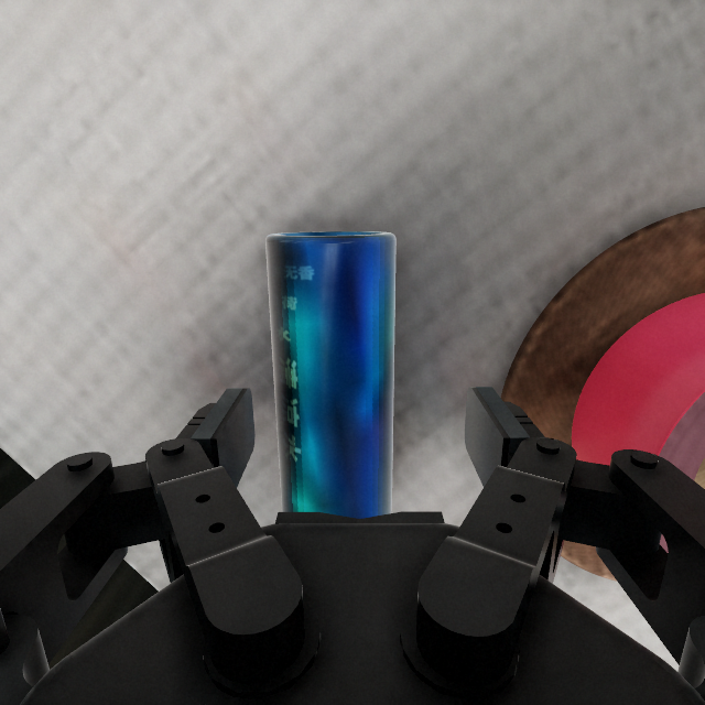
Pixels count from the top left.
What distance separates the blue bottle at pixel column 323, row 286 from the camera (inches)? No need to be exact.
5 inches
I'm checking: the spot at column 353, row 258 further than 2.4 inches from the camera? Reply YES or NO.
YES
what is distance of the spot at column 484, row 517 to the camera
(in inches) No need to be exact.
3 inches
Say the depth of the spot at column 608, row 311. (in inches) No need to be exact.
6 inches
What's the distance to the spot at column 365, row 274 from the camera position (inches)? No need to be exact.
5 inches
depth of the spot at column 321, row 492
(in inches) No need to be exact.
6 inches
